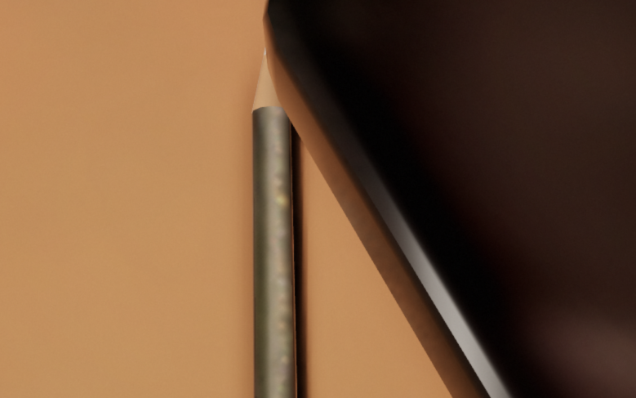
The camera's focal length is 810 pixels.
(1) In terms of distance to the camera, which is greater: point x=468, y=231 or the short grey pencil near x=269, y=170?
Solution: the short grey pencil near x=269, y=170
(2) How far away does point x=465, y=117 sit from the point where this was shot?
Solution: approximately 77mm
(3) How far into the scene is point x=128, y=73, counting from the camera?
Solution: approximately 158mm
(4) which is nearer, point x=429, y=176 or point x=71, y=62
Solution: point x=429, y=176
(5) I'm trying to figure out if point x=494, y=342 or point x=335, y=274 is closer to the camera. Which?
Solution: point x=494, y=342
